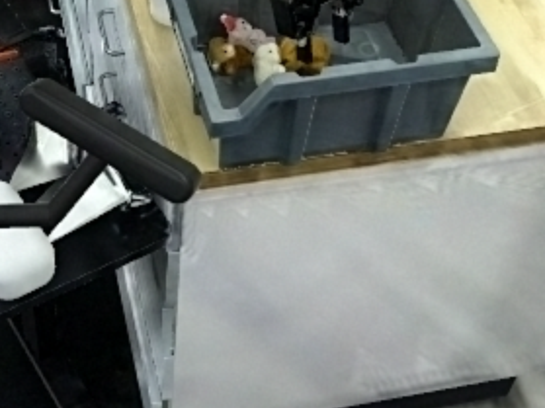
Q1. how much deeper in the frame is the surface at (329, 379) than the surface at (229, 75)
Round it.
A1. 0.5 m

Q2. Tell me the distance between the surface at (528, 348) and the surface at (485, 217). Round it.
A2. 0.5 m

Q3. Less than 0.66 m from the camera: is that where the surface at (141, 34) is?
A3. nope

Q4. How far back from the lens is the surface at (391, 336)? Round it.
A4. 1.8 m

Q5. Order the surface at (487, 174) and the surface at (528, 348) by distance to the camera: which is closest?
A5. the surface at (487, 174)

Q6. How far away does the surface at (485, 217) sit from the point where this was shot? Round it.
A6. 1.6 m

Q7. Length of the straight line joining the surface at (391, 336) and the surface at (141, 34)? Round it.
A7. 0.7 m

